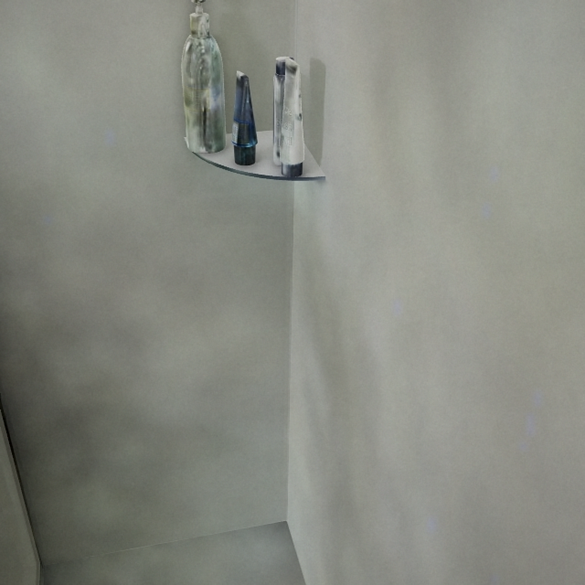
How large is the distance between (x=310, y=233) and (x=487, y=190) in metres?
0.79

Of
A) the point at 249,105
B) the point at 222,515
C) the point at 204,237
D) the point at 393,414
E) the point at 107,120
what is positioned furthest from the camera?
the point at 222,515

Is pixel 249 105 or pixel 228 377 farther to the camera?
pixel 228 377

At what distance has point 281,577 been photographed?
2118 mm

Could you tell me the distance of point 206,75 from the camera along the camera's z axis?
140.2 cm

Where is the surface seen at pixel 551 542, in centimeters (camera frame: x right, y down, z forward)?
(25.7, 24.8, 76.0)

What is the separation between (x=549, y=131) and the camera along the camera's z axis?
67.6cm

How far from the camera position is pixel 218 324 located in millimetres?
1829

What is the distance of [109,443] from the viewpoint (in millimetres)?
1952

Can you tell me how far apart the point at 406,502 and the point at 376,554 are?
0.824ft

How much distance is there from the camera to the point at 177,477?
207.6 centimetres

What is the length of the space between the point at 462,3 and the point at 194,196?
0.91 m

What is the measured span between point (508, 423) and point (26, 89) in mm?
1079

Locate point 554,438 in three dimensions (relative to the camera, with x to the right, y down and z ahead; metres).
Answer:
(0.249, 0.139, 0.731)

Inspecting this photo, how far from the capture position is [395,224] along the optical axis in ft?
3.56

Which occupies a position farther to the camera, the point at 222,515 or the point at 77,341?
the point at 222,515

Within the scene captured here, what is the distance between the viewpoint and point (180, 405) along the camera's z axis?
1939mm
